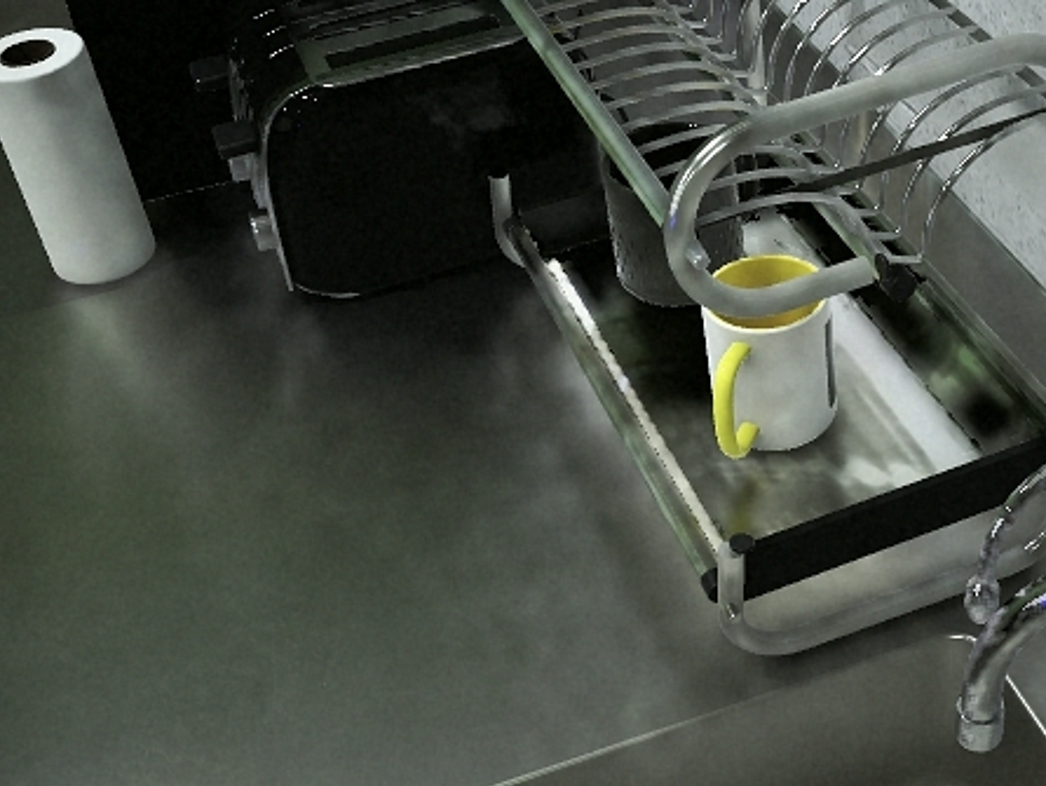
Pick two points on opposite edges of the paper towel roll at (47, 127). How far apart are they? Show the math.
Actual span ≈ 20.8 cm
Edge pixels: (14, 34), (103, 283)
Span in the image = √((103 − 14)² + (283 − 34)²) = 264 px
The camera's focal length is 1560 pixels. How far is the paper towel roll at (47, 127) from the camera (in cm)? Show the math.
Depth = focal length × actual span ÷ span in the image = 1560 × 20.8 ÷ 264 = 122.9 cm
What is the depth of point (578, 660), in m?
0.97
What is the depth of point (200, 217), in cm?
138.6
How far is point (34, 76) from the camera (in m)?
1.19
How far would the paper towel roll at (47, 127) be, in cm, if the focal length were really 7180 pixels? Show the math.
Depth = focal length × actual span ÷ span in the image = 7180 × 20.8 ÷ 264 = 565.7 cm
